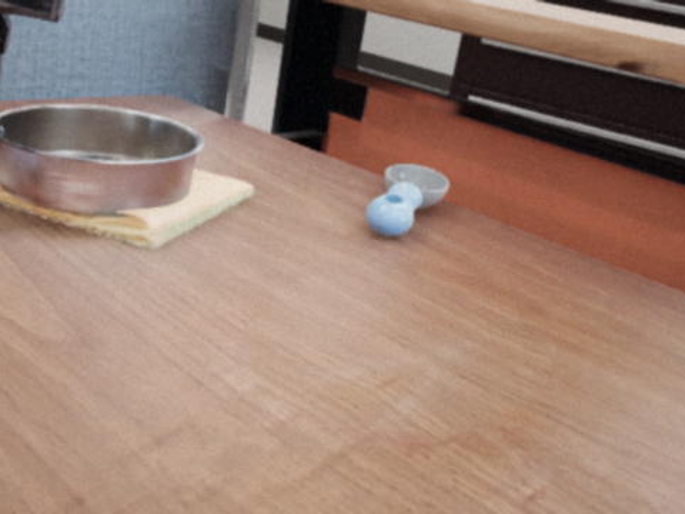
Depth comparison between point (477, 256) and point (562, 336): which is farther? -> Point (477, 256).
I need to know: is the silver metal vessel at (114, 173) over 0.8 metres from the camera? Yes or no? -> No.
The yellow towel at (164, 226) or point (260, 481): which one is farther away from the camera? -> The yellow towel at (164, 226).
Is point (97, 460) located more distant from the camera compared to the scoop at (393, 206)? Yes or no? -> No.
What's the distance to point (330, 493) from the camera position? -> 0.210 metres.
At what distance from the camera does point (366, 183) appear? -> 0.485 metres.
